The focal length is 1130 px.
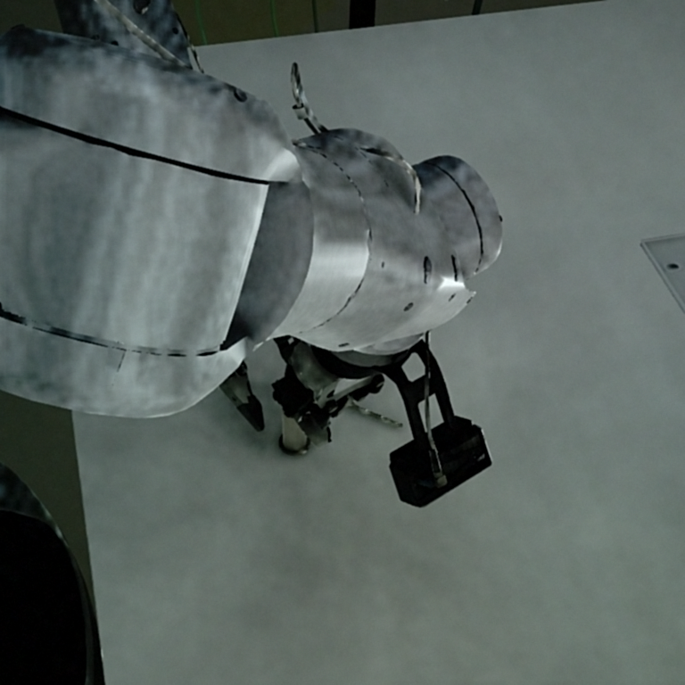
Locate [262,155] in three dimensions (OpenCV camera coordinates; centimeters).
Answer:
(-2.5, -5.9, 36.0)

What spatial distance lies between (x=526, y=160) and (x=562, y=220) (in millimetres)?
102

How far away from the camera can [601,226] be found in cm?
115.7

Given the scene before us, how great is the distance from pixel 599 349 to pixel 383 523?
11.08 inches

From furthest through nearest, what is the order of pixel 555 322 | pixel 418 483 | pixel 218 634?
pixel 555 322, pixel 218 634, pixel 418 483

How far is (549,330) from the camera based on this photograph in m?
1.05

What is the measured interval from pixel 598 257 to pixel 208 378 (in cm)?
80.9

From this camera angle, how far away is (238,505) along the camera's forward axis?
35.72 inches

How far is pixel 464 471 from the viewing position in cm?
77.7

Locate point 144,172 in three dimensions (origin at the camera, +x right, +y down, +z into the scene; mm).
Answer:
(-59, -50, 334)

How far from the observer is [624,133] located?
1268 mm

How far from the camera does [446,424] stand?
2.544ft

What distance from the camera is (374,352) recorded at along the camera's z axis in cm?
71.4

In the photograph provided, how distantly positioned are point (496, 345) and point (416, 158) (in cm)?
28.4

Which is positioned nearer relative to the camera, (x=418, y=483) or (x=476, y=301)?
(x=418, y=483)

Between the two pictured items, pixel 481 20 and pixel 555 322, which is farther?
pixel 481 20

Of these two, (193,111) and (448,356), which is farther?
(448,356)

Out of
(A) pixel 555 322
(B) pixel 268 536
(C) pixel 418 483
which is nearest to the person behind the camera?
(C) pixel 418 483

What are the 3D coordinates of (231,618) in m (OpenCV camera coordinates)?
(-0.082, 0.205, 0.838)

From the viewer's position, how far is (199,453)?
3.090 feet

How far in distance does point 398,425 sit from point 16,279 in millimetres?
649

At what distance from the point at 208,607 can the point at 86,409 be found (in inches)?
20.49

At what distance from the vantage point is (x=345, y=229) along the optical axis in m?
0.45
